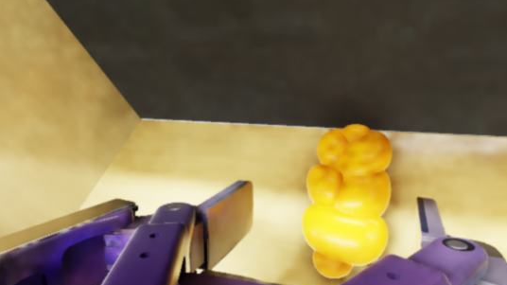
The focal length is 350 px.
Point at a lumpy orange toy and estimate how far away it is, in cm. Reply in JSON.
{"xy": [352, 223], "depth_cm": 14.9}
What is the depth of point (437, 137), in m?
0.188
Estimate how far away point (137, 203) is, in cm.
21.8
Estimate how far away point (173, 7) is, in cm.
17.7
